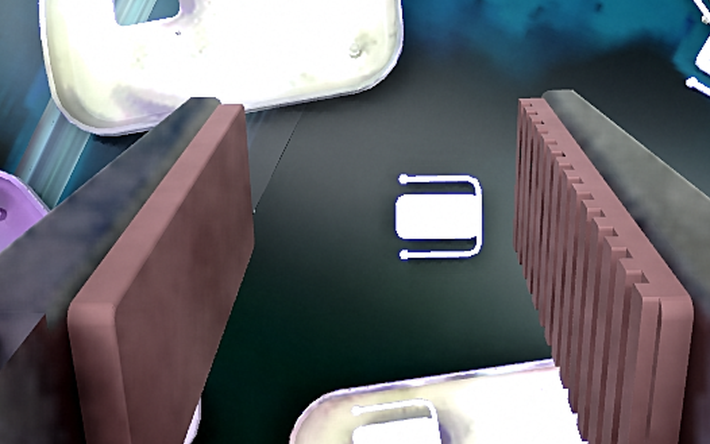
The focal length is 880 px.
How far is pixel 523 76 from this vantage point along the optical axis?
0.705 ft

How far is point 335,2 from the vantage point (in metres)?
0.217

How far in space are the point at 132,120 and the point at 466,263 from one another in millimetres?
90

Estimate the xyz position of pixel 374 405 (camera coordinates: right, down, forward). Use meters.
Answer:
(0.005, 0.043, 0.207)

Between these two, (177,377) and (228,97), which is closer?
(177,377)

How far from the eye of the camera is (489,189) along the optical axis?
214mm

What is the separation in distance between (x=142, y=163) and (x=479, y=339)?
14.2 centimetres

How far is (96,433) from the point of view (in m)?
0.059

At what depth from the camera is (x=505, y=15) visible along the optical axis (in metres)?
0.216

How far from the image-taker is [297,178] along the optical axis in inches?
8.54

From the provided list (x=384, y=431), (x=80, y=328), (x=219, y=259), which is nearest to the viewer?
(x=80, y=328)

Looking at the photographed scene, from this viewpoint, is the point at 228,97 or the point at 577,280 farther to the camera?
the point at 228,97

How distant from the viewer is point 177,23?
220mm

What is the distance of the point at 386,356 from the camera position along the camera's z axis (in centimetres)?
21.2

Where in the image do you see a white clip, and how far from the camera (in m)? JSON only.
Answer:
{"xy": [455, 216], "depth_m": 0.209}

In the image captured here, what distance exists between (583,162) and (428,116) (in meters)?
0.136

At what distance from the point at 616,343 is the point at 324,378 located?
156 millimetres

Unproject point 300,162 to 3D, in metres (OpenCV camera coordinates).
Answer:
(-0.014, -0.015, 0.217)
